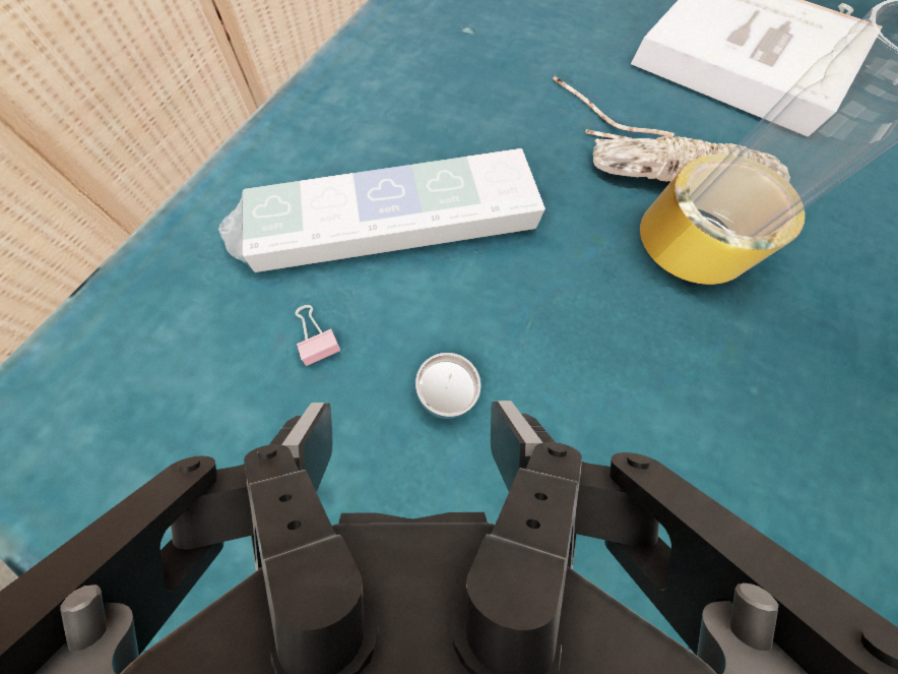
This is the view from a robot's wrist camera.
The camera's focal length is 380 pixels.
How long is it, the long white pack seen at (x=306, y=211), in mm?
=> 303
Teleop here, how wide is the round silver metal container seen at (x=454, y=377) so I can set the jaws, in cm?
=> 5
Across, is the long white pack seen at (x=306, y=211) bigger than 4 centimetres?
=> Yep
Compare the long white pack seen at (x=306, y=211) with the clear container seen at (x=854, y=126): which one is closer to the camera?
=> clear container
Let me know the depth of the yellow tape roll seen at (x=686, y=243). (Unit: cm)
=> 32
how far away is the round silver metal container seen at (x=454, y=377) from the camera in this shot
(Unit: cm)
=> 32
